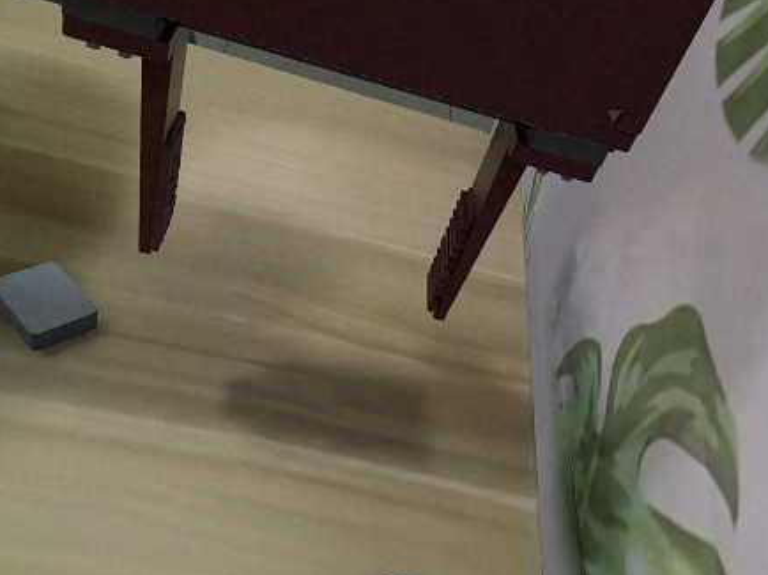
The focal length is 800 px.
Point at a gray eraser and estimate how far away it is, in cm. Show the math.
Location: (43, 294)
Edges: (14, 328), (72, 281)
Span in pixels = √((72 - 14)² + (328 - 281)²) = 75 px
True span ≈ 3.0 cm
Depth = focal length · true span / span in pixels = 800 · 3.0 / 75 = 32.0 cm
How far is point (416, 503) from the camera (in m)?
0.323
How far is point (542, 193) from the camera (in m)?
0.605
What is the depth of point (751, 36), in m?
0.354
